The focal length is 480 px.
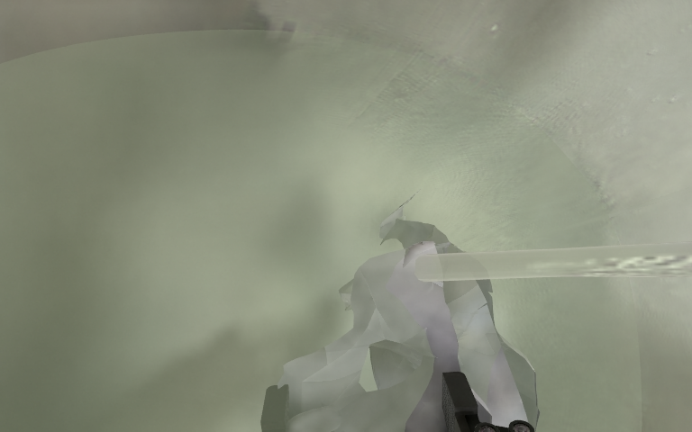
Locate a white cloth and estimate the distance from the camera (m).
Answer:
(428, 302), 0.188 m

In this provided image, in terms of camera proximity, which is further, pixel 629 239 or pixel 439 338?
pixel 629 239

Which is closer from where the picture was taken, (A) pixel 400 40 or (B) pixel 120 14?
(B) pixel 120 14

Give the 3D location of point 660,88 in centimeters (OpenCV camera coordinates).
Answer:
(16.1, -6.5, 24.5)

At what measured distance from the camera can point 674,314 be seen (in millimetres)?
289

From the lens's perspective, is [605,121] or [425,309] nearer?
[425,309]

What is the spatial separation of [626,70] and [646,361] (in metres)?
0.177

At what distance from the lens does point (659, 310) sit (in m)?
0.293

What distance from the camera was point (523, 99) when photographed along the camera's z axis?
0.784 ft

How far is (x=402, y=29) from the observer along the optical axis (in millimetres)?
188

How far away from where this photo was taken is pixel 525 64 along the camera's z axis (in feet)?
0.733

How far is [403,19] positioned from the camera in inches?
7.24

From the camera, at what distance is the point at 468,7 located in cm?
19.1

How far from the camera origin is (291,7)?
0.518 ft

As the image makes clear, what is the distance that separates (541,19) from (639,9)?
0.047 meters

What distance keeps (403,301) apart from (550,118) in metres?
0.137

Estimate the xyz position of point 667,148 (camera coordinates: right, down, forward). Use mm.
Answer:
(178, -37, 265)

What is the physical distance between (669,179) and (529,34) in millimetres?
135
